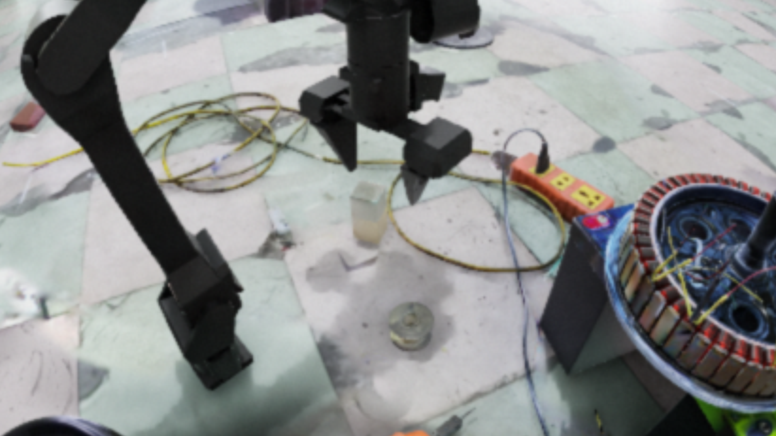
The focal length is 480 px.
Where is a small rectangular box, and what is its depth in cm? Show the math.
Position in the image: (371, 221)
Endpoints: (368, 181), (368, 241)
Span in the image = 241 - 181 = 60 px
True span: about 8.1 cm
Depth = focal length * true span / span in the image = 480 * 8.1 / 60 = 64.8 cm
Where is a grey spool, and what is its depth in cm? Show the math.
Position in the image: (418, 331)
Endpoints: (411, 301), (411, 350)
Span in the image = 350 - 301 = 49 px
True span: about 5.4 cm
Depth = focal length * true span / span in the image = 480 * 5.4 / 49 = 52.9 cm
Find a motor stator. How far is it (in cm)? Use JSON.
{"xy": [737, 342], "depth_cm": 25.4}
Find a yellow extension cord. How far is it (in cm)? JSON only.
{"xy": [201, 110], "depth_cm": 84.9}
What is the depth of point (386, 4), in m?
0.368
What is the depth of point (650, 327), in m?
0.300
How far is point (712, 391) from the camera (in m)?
0.269
